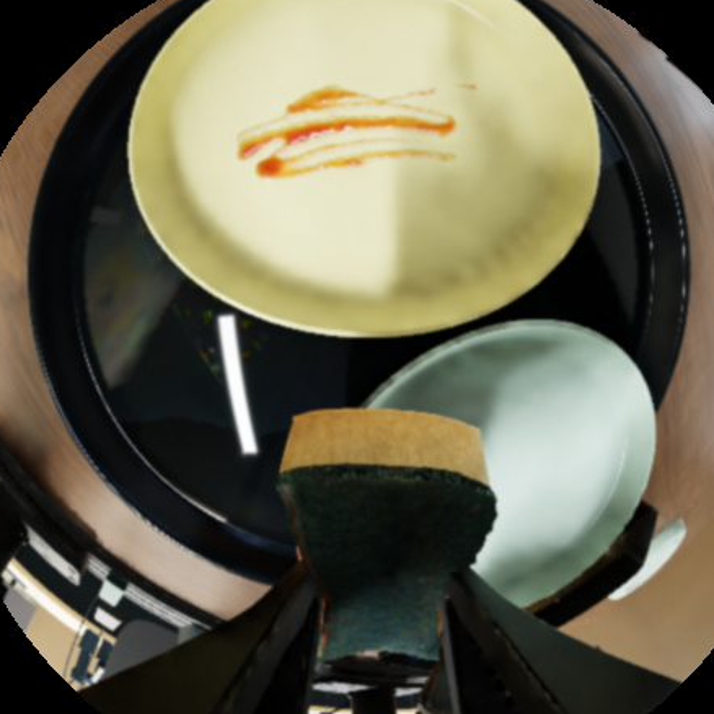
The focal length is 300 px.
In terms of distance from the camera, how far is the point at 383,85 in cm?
8.4

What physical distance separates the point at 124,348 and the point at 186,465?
0.070 m

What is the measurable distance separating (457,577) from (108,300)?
175 mm

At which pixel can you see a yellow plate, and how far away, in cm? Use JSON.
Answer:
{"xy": [416, 105], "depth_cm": 8.7}

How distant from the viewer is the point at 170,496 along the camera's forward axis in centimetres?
14.0

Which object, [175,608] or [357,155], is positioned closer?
[357,155]

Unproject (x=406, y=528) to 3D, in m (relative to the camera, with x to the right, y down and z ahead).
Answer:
(0.011, 0.039, 0.060)

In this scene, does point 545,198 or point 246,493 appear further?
point 246,493

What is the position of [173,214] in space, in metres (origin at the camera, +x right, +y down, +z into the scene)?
(-0.070, -0.055, 0.091)

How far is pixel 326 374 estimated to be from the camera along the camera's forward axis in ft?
0.405

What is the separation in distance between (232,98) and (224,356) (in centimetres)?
11.1

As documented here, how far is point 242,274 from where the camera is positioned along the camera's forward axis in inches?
4.02

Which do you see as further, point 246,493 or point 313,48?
point 246,493

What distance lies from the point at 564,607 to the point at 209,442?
0.403m

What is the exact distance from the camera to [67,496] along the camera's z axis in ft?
0.507

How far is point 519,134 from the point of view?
8.9 centimetres

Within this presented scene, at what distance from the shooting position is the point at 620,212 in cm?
10.0

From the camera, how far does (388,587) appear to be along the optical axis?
63 mm
